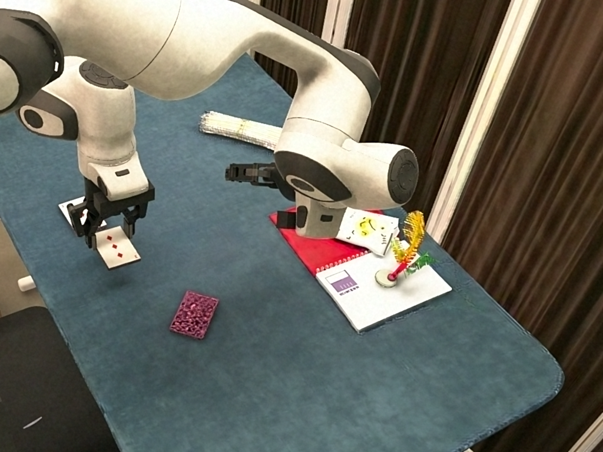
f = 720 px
Input: I want to know how far point 36,33 is from the camera.
[A] 0.179 metres [B] 0.629 metres [C] 0.335 metres [D] 1.179 metres
Output: B
Input: I want to know how far point 192,5 is from the camera.
[A] 1.384 metres [B] 2.685 metres [C] 0.713 metres
Output: C
Input: I want to know how far the colorful ornament at 385,274 is from the camera.
[A] 1.343 metres [B] 0.797 metres
Output: A
